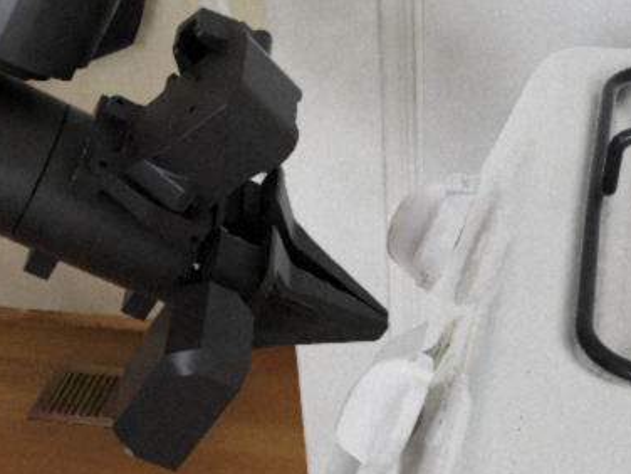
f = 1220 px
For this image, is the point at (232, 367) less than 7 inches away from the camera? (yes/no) No
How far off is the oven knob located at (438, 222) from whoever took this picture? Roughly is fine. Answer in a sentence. It's about 22 inches away.
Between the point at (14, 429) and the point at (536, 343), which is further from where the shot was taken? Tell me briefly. Farther: the point at (14, 429)
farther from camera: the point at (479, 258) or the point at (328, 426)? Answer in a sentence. It would be the point at (328, 426).
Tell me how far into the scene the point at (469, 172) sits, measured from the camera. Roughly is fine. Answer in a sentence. It's roughly 30 inches from the lens.
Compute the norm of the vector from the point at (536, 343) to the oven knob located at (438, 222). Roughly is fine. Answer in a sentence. My estimate is 6 inches.
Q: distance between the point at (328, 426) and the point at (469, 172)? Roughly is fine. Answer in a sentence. I'd say 10 inches.
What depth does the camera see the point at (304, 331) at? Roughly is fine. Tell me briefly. Looks like 20 inches.
